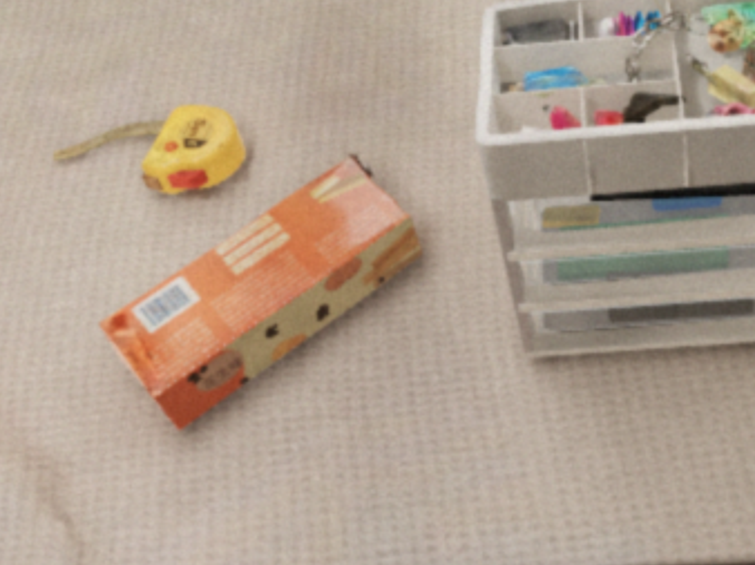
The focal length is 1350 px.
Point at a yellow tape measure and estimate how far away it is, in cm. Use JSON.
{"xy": [179, 161], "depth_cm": 108.9}
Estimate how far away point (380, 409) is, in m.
0.965
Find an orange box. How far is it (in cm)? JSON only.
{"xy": [295, 282], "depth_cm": 97.9}
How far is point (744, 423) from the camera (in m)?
0.929
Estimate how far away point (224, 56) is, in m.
1.214
